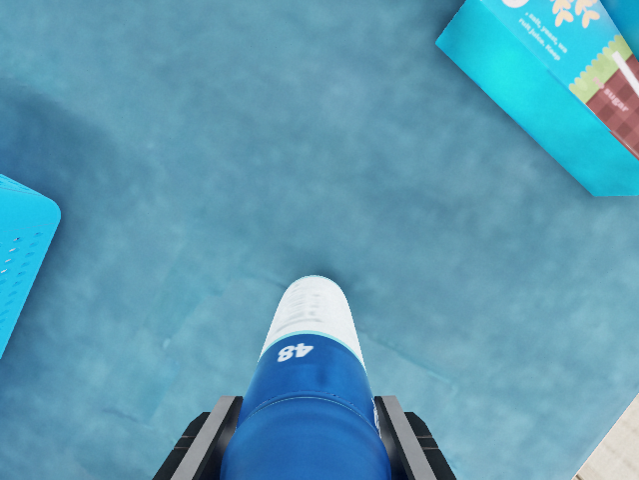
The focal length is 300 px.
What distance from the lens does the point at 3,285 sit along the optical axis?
0.189 m

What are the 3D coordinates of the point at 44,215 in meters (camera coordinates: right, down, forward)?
(-0.183, -0.016, 0.197)

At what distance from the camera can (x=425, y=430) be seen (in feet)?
0.296

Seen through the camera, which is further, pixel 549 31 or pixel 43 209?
pixel 43 209

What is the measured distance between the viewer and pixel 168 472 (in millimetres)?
76

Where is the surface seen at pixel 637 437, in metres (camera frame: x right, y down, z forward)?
(0.636, 0.394, 0.592)

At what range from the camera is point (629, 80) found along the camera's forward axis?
15.9 cm

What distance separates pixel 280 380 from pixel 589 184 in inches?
9.85

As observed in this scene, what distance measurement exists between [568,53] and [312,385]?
20.8 centimetres

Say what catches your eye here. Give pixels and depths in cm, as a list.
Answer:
- blue-capped bottle (319,338): 11.5 cm

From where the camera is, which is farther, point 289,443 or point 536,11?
point 536,11

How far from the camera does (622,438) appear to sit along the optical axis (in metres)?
0.610

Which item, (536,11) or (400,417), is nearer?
(400,417)

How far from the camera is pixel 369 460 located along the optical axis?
0.071 m

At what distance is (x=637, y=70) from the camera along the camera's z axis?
159 millimetres

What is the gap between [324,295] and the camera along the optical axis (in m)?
0.170

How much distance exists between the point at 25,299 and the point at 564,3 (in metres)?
0.394

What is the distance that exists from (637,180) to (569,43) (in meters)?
0.093
